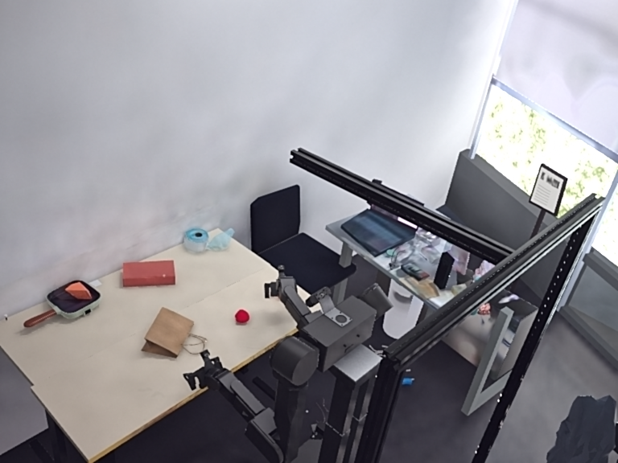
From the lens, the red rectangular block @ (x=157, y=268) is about 2.79 metres away.
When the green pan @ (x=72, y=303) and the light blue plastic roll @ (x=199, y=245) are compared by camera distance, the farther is the light blue plastic roll.
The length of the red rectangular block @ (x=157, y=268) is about 0.23 metres.
